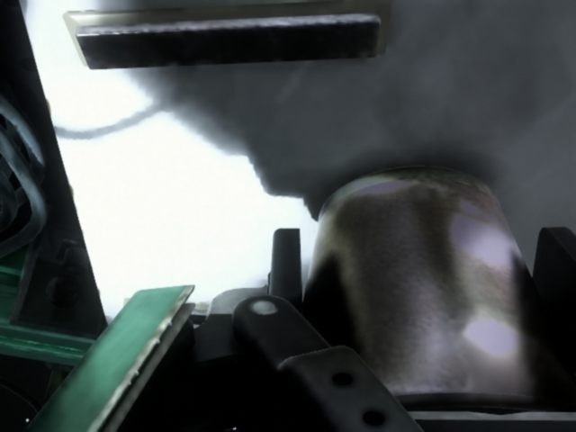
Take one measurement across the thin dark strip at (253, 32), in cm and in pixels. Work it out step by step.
Actual span ≈ 5.9 cm
Opposite edges: (73, 41), (388, 27)
Apparent span = √((388 − 73)² + (41 − 27)²) = 315 px
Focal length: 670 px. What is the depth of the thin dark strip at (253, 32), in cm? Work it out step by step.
Distance from the camera = focal length × actual span / apparent span = 670 × 5.9 / 315 = 12.5 cm
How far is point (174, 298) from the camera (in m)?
0.118
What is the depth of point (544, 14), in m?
0.126
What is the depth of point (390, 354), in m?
0.130
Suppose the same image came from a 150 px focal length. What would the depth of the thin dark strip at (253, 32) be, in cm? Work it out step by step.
Distance from the camera = focal length × actual span / apparent span = 150 × 5.9 / 315 = 2.8 cm
